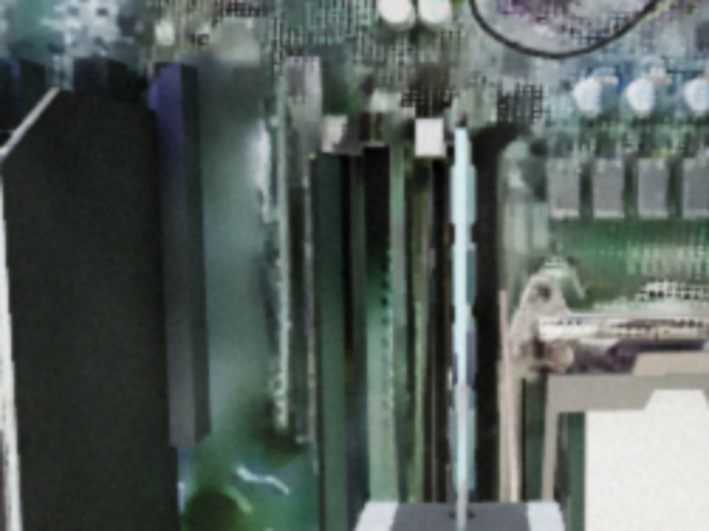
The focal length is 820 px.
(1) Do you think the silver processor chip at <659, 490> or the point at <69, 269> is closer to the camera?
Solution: The point at <69, 269>.
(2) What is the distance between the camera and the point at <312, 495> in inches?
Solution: 8.4 inches.
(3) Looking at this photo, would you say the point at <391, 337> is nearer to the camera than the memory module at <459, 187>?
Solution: No.
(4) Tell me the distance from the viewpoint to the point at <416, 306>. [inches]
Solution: 7.8 inches.
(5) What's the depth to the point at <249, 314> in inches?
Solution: 8.4 inches.
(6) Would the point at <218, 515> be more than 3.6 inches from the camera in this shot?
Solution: Yes.
